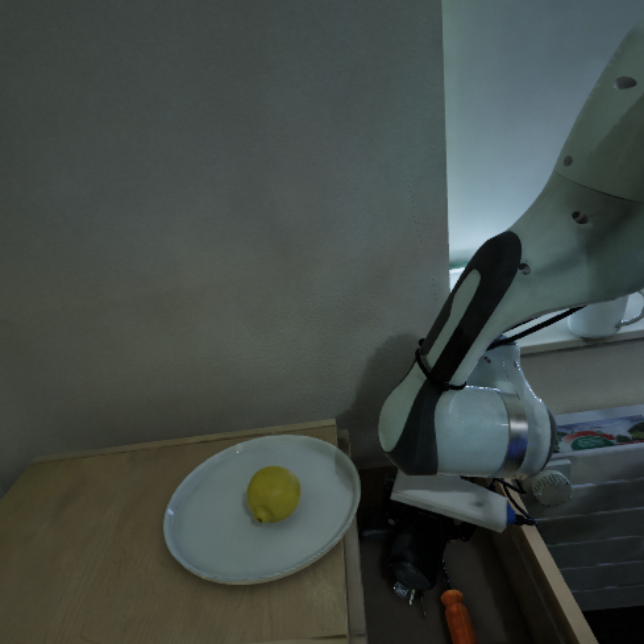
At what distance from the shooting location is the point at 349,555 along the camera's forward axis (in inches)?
21.50

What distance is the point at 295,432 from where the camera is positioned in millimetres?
750

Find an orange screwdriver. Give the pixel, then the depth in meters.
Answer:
(461, 634), 0.539 meters

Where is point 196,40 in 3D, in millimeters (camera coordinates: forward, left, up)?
(659, 169, 368)

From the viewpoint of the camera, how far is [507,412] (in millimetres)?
451

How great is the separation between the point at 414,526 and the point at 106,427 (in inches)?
24.22

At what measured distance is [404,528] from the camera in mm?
670

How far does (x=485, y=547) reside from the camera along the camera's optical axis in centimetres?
68.3

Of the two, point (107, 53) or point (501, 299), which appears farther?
point (107, 53)

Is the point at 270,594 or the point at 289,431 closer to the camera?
the point at 270,594

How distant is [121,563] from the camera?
544mm

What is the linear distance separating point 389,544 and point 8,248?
30.84 inches

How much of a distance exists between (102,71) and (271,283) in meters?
0.370

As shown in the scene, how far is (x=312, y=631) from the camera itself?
16.87 inches

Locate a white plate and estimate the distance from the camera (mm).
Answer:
[199, 514], 594 mm

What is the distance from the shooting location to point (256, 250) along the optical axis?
2.499 ft

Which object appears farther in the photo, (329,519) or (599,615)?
(599,615)

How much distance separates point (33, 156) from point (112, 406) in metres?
0.437

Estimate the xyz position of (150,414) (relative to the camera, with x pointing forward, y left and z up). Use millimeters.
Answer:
(874, 335, -185)

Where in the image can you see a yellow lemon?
(274,490)
